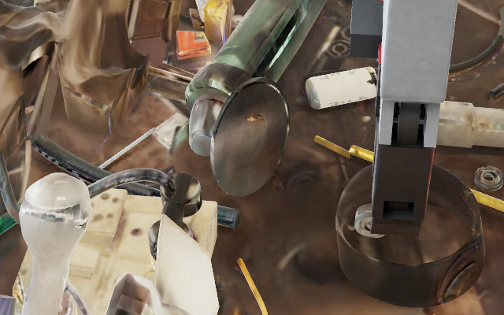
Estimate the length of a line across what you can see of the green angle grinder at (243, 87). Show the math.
True size ≈ 8.4 cm
Edges: (196, 74), (287, 100)
Size in the image = √((287 − 196)² + (100 − 74)²) = 95 px
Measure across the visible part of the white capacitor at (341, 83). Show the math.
True size ≈ 2.8 cm
Edges: (339, 72), (345, 103)
Size in the image = √((345 − 339)² + (103 − 72)²) = 32 px
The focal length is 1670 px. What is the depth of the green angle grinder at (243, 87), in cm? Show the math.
Distance = focal length × true size ÷ size in the image = 1670 × 8.4 ÷ 95 = 147.7 cm
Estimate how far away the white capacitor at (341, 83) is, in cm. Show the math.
Distance = focal length × true size ÷ size in the image = 1670 × 2.8 ÷ 32 = 146.1 cm
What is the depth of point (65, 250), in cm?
121.3
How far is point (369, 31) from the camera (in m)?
1.22
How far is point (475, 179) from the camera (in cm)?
142.3
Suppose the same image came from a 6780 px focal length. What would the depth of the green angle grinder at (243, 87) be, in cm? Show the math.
Distance = focal length × true size ÷ size in the image = 6780 × 8.4 ÷ 95 = 599.5 cm
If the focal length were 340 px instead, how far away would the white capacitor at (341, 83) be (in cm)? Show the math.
Distance = focal length × true size ÷ size in the image = 340 × 2.8 ÷ 32 = 29.7 cm
